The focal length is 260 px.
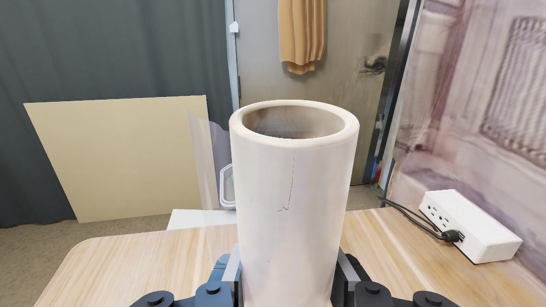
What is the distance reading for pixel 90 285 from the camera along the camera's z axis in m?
0.387

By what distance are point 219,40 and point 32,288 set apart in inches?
63.00

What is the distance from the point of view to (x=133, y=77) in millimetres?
1407

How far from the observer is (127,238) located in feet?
1.536

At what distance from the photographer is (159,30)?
4.346ft

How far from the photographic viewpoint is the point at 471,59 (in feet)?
1.527

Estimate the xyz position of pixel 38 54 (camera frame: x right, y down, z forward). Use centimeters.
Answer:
(-116.4, -49.3, 128.1)

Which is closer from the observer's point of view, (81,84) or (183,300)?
(183,300)

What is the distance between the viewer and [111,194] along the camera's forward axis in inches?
65.58

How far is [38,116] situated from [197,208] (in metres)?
1.028

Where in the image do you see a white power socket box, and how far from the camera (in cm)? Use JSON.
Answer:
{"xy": [457, 216], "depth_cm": 45.1}

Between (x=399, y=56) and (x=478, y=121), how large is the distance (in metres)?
1.279

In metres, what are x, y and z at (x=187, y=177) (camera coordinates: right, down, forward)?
(-0.564, 0.156, 1.703)

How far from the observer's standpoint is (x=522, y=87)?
38.4 cm

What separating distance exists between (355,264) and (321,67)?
1626 millimetres

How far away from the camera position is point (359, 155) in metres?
1.980

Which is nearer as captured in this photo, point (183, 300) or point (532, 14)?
point (183, 300)

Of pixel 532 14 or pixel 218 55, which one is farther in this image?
pixel 218 55
